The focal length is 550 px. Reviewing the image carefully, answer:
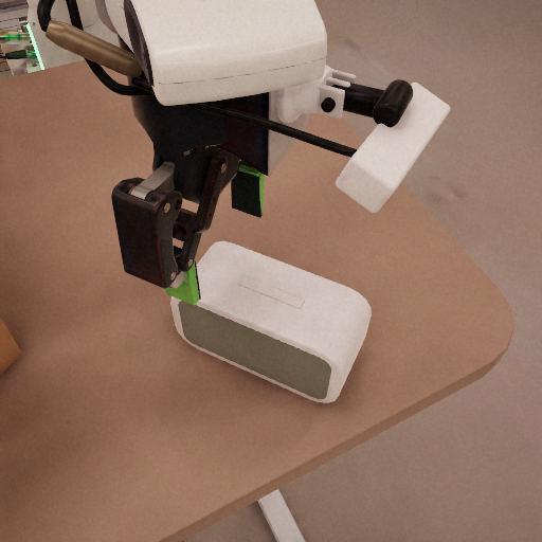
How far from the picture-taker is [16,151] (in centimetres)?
60.0

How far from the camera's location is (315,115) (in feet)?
2.14

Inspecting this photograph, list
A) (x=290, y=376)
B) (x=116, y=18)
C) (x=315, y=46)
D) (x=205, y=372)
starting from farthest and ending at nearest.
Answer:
(x=205, y=372) > (x=290, y=376) > (x=116, y=18) > (x=315, y=46)

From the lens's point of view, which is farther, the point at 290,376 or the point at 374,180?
the point at 290,376

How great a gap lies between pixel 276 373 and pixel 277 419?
3.4 centimetres

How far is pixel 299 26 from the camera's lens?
0.19 meters

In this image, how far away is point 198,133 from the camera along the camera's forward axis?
0.866 ft

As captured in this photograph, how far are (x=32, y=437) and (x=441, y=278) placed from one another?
35.6 centimetres

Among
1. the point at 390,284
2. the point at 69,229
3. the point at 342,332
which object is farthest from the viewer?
the point at 69,229

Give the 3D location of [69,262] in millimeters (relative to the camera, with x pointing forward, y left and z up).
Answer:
(499, 183, 8)

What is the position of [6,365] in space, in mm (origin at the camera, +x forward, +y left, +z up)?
(424, 203, -73)

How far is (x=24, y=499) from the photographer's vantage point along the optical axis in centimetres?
36.4

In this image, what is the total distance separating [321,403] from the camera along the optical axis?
41.2cm

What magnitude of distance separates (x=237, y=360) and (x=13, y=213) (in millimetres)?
284

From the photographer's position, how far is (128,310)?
1.524 ft

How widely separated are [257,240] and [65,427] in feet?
0.76

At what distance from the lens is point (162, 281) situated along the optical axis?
0.29 metres

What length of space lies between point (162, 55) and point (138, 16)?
0.02 m

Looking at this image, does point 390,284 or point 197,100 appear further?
point 390,284

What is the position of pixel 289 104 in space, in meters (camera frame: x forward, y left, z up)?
(0.250, -0.008, 0.076)

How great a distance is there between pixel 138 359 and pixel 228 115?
25.7 cm

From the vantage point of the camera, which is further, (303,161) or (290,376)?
(303,161)

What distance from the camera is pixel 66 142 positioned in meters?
0.61
